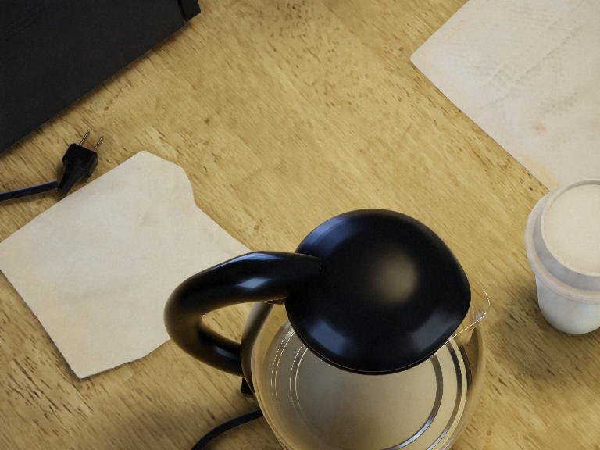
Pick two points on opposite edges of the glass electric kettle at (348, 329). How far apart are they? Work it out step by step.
True span ≈ 21.1 cm
Endpoints: (165, 329), (483, 329)
Apparent span = 483 - 165 = 318 px
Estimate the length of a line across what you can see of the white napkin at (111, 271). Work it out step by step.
True span ≈ 14.7 cm
Endpoints: (40, 323), (199, 208)
Apparent span = √((199 - 40)² + (323 - 208)²) = 196 px
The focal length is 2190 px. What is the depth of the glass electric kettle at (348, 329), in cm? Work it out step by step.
Depth = focal length · true span / apparent span = 2190 · 21.1 / 318 = 145.3 cm
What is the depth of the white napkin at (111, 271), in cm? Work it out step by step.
Depth = focal length · true span / apparent span = 2190 · 14.7 / 196 = 164.2 cm
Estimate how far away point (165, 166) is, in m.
1.652
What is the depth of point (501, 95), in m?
1.680
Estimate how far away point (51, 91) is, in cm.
162.3
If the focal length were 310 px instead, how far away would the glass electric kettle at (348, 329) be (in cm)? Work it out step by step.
Depth = focal length · true span / apparent span = 310 · 21.1 / 318 = 20.6 cm
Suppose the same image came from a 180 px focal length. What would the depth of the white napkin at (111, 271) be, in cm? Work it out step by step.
Depth = focal length · true span / apparent span = 180 · 14.7 / 196 = 13.5 cm
